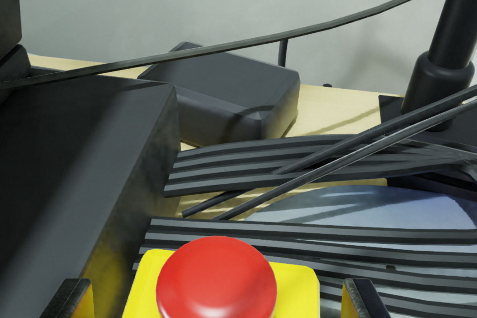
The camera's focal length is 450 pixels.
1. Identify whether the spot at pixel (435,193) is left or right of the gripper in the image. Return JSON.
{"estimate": "right"}
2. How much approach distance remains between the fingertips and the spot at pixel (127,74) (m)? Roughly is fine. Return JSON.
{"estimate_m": 0.29}
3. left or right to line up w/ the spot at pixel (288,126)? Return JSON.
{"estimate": "right"}
